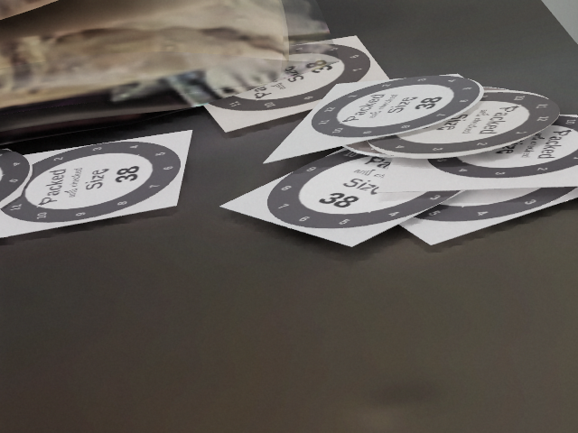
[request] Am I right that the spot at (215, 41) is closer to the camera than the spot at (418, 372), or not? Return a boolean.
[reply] False
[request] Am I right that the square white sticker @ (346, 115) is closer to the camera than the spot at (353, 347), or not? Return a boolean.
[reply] False
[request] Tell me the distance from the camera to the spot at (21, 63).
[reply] Depth: 59.7 centimeters.
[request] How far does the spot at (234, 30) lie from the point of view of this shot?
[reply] The spot at (234, 30) sits about 62.0 centimeters away.
